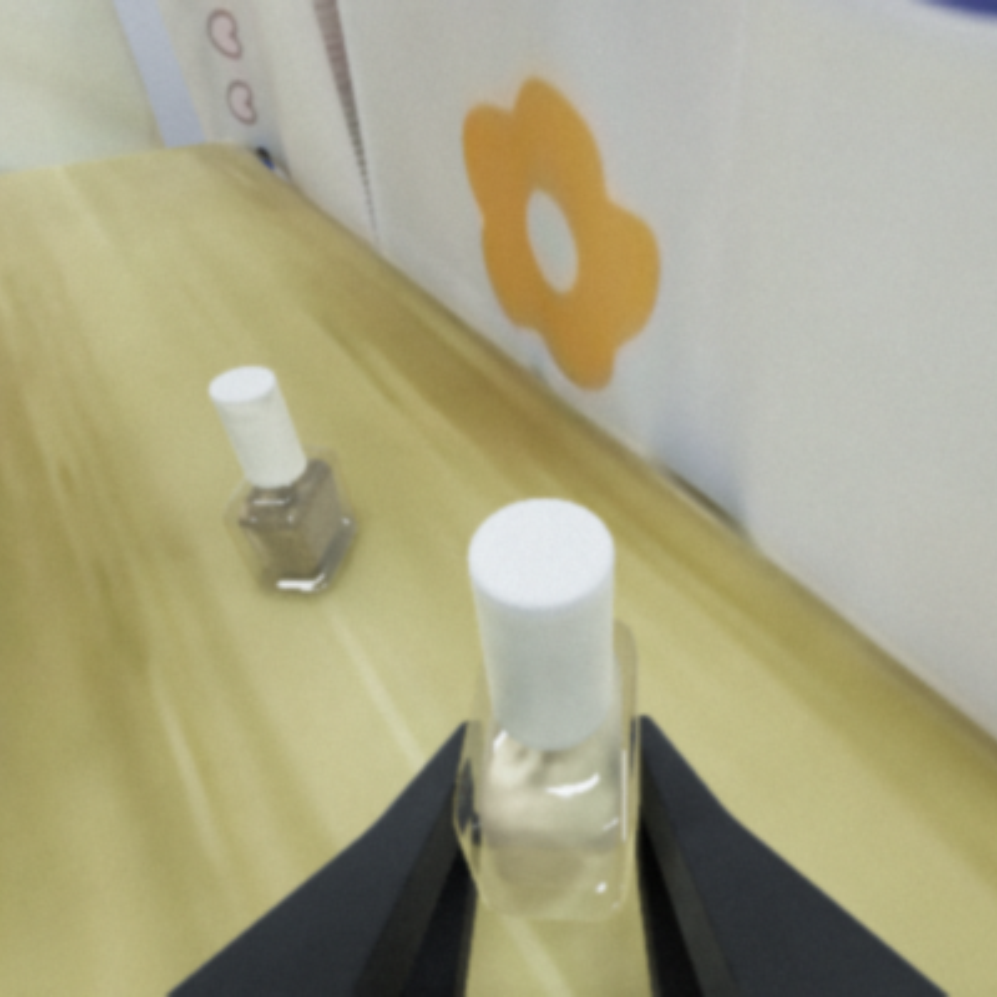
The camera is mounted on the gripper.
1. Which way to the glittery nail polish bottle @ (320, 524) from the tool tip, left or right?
Left, no doubt.
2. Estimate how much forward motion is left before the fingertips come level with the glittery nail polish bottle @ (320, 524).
0.093m from the fingertips.
